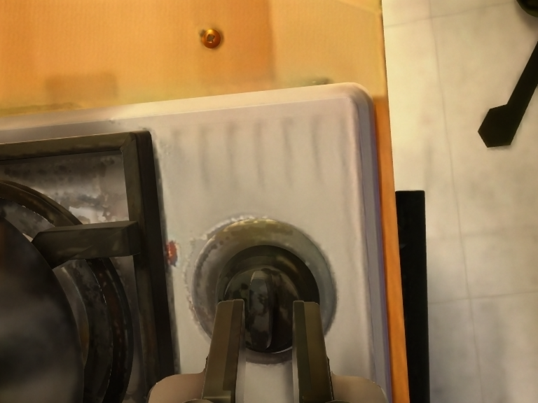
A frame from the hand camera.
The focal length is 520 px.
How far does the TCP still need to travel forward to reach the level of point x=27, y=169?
The fingertips would draw level with point x=27, y=169 after a forward move of 5.9 cm.
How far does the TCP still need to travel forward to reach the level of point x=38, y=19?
The fingertips would draw level with point x=38, y=19 after a forward move of 9.1 cm.
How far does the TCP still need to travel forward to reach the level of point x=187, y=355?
The fingertips would draw level with point x=187, y=355 after a forward move of 3.1 cm.
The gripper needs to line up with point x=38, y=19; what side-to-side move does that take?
Laterally, point x=38, y=19 lies away from the gripper tips by 8.8 cm to the left.
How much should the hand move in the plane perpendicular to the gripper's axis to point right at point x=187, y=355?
Getting the TCP in line with point x=187, y=355 takes 2.9 cm to the left and 3.2 cm down.
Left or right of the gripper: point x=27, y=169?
Relative to the end effector, point x=27, y=169 falls on the left.
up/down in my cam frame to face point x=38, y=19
In the wrist camera image, pointing straight at point x=38, y=19 requires the gripper to move up.
